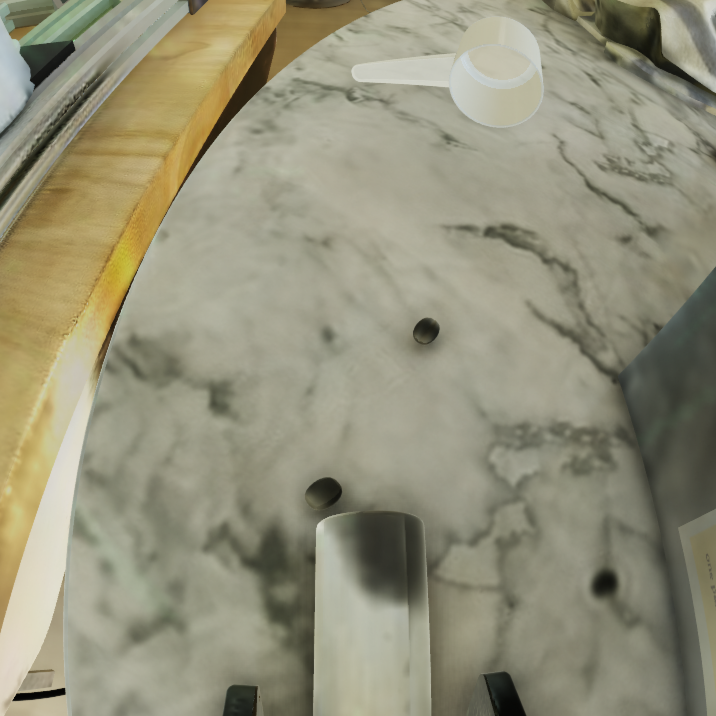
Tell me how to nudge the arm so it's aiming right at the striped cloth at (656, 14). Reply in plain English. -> The offset is 22.4 cm right and 26.2 cm up.
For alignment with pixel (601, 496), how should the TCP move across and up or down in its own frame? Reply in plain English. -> Aligning the claw with pixel (601, 496) in the gripper frame takes 7.7 cm right and 2.5 cm up.
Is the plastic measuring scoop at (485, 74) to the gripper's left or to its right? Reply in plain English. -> Confirmed: right.
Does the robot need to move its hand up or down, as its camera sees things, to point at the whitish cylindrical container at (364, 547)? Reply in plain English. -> Up, in its own frame.
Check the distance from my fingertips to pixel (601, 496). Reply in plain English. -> Looks like 9.2 cm.
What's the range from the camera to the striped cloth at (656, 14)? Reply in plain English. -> Depth: 24.8 cm.
